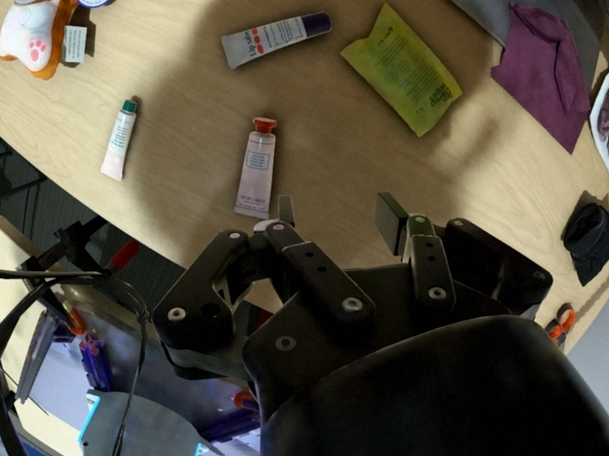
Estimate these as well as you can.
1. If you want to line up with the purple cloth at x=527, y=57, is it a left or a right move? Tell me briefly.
Right, judging by the image.
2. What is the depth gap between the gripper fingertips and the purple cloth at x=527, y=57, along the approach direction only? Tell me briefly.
6.7 cm in the pointing direction.
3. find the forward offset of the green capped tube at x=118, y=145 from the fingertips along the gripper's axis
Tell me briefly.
Roughly 6.3 cm ahead of the tips.
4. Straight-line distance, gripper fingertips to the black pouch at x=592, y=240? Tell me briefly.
That's about 37.8 cm.
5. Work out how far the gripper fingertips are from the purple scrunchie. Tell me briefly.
My estimate: 39.0 cm.
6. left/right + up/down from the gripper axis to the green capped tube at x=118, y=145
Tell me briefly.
Move the gripper 16.8 cm left and 2.8 cm up.
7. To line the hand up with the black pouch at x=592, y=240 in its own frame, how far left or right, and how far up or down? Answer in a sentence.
It's 37.1 cm right and 7.0 cm down in the gripper's frame.
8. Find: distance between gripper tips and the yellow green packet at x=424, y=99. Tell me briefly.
Close to 11.9 cm.
